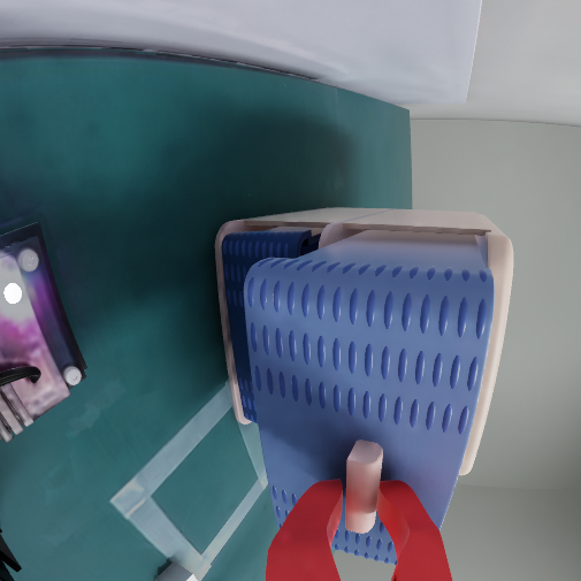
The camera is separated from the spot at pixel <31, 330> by 8.7 centimeters.
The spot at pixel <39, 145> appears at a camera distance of 8.8 centimeters.
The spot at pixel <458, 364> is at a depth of 7.1 centimeters.
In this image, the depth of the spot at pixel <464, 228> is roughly 13.9 centimeters.
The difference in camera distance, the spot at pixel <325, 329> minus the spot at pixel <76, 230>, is -2.2 centimeters.
